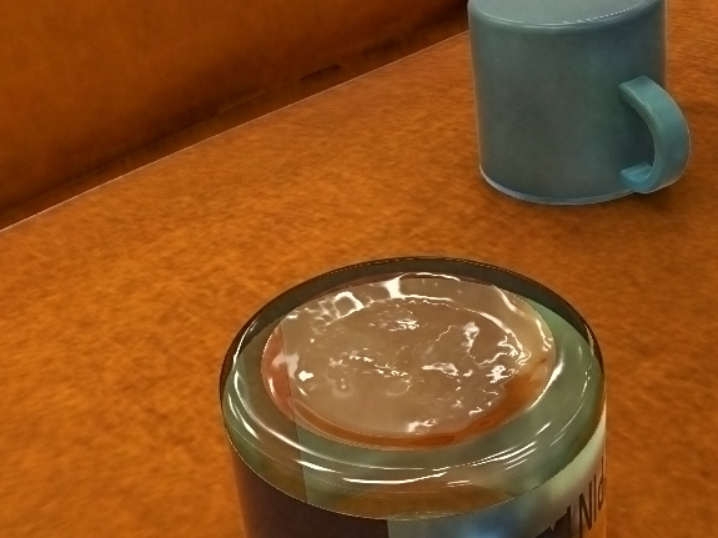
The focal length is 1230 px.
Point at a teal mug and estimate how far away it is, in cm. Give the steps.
Pixel: (611, 116)
Edge pixels: (474, 92), (666, 73)
Apparent span = sqrt((666 - 474)^2 + (92 - 73)^2) = 193 px
Physical span: about 7.9 cm
Depth = focal length * physical span / apparent span = 1230 * 7.9 / 193 = 50.3 cm
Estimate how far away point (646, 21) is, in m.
0.493
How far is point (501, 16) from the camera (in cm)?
50.4
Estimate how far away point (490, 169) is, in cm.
54.5
